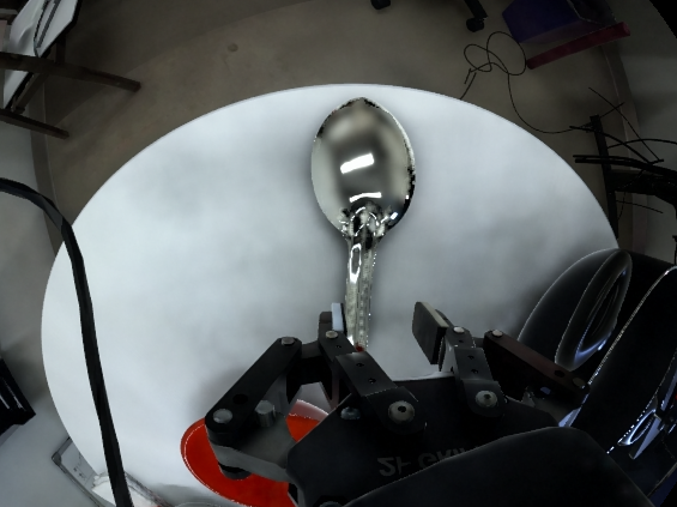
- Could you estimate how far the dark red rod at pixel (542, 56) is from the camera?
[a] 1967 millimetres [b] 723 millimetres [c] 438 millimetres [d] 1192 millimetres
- [b]
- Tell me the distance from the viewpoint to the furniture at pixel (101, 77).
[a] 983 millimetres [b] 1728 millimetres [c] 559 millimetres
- [c]
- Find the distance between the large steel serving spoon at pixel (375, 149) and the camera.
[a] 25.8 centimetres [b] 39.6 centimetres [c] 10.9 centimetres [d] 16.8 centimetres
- [d]
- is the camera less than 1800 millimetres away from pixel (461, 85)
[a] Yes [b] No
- [a]
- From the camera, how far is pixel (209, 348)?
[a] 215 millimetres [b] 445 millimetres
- [a]
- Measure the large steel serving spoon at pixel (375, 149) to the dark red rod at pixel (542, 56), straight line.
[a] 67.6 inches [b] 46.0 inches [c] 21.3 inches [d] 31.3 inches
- [b]
